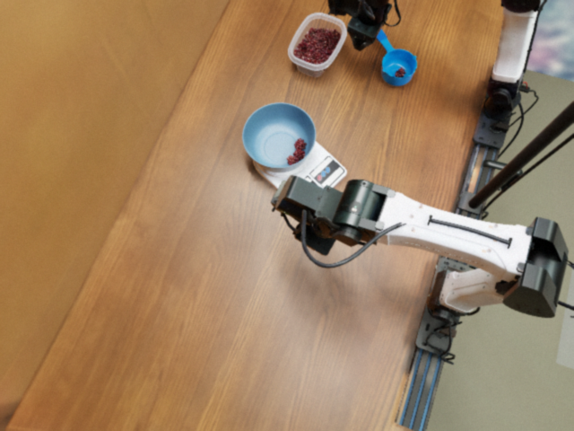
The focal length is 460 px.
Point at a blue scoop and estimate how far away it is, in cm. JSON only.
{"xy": [402, 60], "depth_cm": 118.9}
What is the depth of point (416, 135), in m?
1.134
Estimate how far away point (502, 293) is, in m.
0.627
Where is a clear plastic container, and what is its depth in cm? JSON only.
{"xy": [331, 21], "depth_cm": 117.6}
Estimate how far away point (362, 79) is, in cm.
119.2
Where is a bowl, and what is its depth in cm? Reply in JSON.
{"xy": [280, 118], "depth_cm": 110.3}
